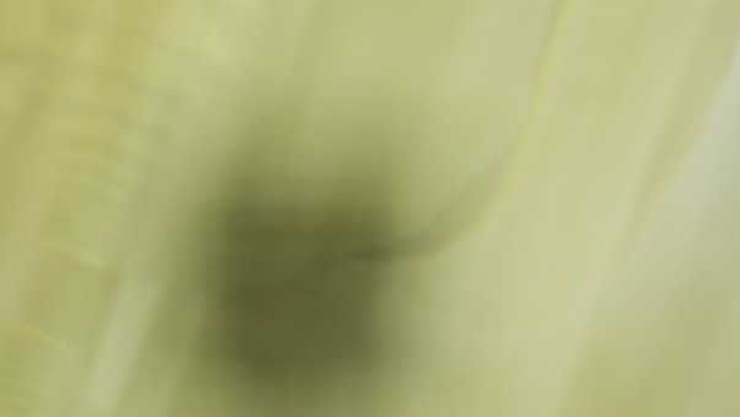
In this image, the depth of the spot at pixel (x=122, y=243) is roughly 16.1 cm.
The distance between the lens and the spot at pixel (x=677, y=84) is 17.2 cm.
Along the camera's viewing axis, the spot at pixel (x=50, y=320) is 16.0 cm out.
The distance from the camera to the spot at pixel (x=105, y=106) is 15.9 cm.
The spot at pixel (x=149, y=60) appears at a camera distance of 15.9 cm.
